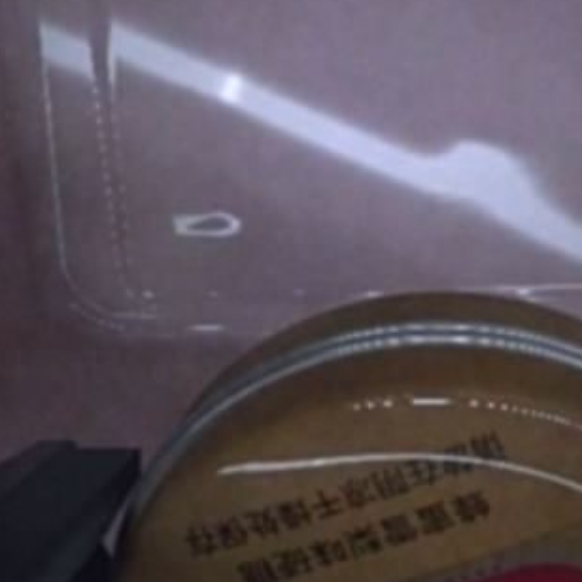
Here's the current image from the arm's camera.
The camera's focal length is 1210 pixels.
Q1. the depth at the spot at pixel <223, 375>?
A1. roughly 13.4 centimetres

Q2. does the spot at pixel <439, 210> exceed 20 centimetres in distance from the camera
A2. yes

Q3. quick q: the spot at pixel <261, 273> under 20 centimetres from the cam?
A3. no

